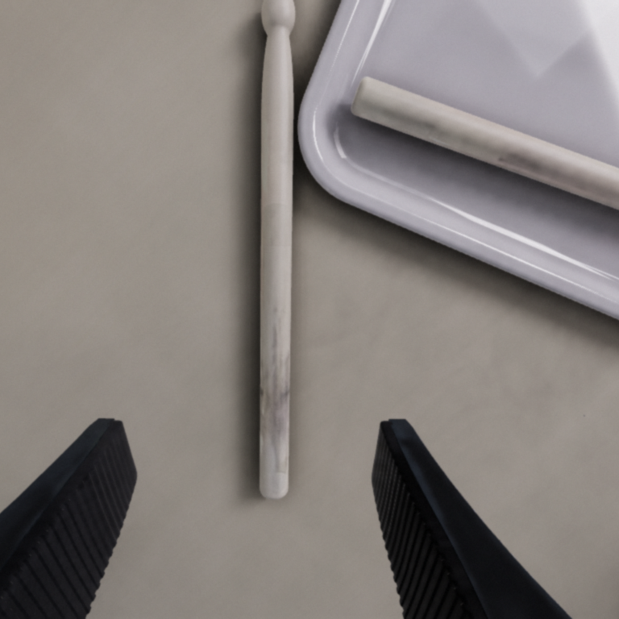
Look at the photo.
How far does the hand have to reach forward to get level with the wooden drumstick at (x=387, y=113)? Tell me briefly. About 4.4 in, forward only.
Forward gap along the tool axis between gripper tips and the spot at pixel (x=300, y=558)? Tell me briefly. Still 1.6 in.
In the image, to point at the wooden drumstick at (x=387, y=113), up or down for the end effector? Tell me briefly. Up.
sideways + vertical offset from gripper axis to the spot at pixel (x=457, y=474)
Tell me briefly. You'd move 3.8 in to the right and 3.7 in down.
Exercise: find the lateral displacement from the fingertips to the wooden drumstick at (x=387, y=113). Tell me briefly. Around 2.0 in to the right.
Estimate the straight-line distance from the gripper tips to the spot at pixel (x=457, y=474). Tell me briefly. Something like 5.8 in.
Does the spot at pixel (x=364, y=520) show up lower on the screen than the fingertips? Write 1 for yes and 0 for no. 1.
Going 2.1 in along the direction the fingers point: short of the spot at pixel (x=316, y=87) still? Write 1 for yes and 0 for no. 1
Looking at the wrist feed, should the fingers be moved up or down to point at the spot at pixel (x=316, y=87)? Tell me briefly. Should be up.
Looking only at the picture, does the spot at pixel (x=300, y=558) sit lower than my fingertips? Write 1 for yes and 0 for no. 1.
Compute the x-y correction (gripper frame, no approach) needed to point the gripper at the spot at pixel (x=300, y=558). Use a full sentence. The gripper should go 0.7 in to the right and 5.4 in down.
